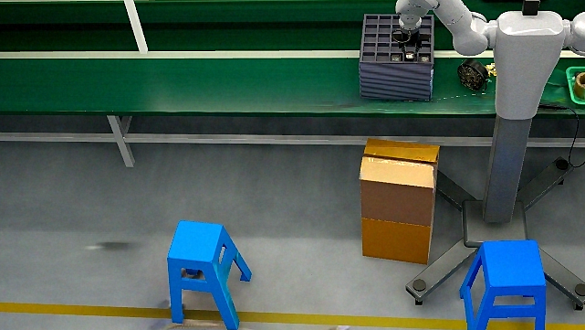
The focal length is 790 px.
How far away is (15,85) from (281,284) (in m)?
1.48

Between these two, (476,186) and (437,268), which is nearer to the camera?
(437,268)

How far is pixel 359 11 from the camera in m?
3.66

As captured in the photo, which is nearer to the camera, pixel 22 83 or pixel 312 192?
pixel 22 83

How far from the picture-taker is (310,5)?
12.205 ft

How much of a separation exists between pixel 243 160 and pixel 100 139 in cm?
73.1

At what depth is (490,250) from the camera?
3.12 metres

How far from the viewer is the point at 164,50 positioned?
359.7cm

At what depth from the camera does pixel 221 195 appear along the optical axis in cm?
399.8

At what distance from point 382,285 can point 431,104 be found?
87.7 cm

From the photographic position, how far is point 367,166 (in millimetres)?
3251

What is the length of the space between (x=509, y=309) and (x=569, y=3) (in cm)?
142.4

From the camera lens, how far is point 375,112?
3.22 meters

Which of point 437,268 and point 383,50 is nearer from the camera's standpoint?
point 383,50

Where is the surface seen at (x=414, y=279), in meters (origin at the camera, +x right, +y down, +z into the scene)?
(0.529, 0.494, 3.434)

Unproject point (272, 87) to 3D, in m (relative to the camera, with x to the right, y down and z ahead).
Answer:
(-0.085, -0.328, 3.367)

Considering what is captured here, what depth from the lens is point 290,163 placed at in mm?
4097
